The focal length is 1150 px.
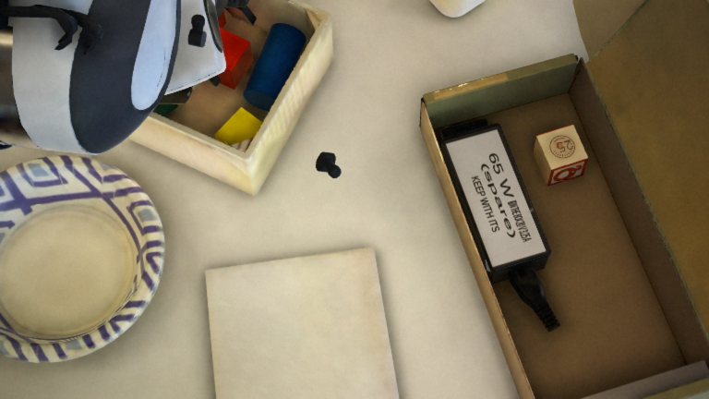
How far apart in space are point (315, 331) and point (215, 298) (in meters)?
0.074

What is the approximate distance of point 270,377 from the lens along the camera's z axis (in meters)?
0.779

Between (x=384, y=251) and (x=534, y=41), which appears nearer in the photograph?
(x=384, y=251)

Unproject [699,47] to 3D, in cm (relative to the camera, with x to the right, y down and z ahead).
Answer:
(22.3, -9.8, 74.2)

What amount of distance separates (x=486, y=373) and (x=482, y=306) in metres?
0.049

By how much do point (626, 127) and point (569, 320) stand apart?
140mm

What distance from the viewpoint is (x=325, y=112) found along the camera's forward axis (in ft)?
2.858

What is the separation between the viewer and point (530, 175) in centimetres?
84.6

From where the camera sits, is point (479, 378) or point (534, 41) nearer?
point (479, 378)

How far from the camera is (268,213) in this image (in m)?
0.838

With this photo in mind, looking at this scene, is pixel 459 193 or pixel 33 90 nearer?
pixel 33 90

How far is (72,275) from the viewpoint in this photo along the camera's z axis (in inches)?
32.11

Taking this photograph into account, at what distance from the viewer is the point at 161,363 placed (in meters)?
0.793

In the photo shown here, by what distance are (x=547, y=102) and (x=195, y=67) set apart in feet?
1.075

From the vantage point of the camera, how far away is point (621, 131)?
0.808 m

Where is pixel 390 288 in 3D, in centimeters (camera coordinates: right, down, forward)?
(2.5, 6.3, 81.4)

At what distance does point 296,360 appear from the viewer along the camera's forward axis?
78.4cm
